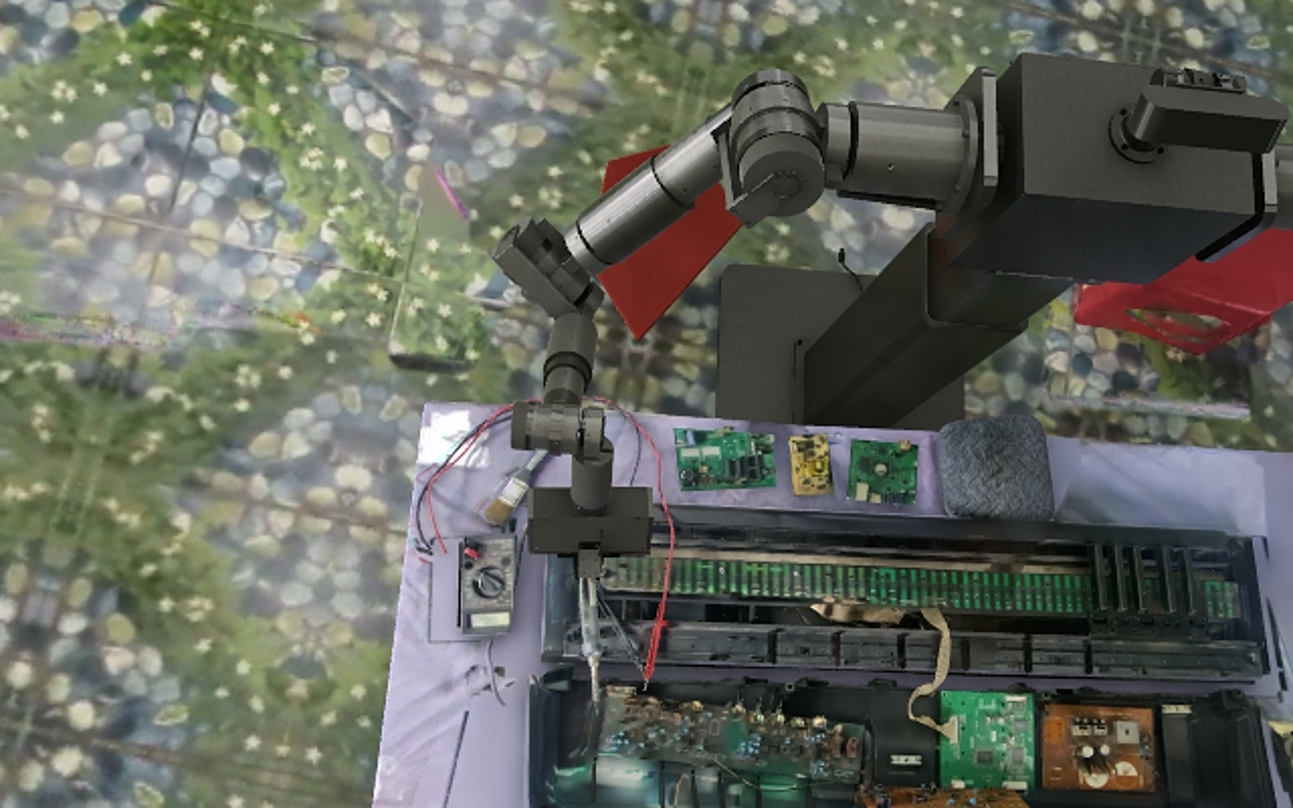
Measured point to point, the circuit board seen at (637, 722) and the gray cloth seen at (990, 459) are 0.6 m apart.
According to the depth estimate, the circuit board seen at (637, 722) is 2.0 m from the camera.
